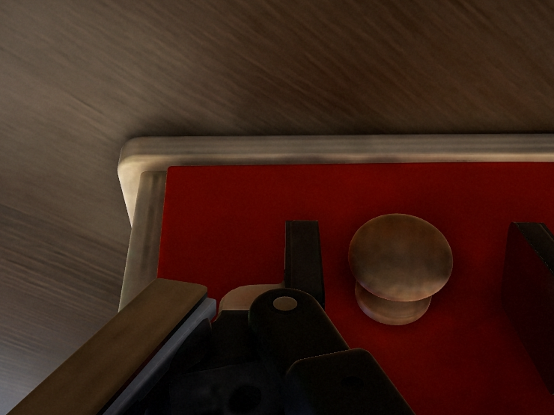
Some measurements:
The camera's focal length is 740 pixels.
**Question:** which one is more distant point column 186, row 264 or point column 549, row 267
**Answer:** point column 186, row 264

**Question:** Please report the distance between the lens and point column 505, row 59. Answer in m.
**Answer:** 0.193m

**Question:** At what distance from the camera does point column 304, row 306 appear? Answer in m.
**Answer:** 0.122m

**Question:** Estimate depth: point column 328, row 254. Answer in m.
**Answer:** 0.187m

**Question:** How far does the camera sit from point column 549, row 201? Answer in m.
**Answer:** 0.199m

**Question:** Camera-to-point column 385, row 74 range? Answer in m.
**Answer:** 0.197m

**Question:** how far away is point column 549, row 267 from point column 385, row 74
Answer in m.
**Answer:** 0.076m

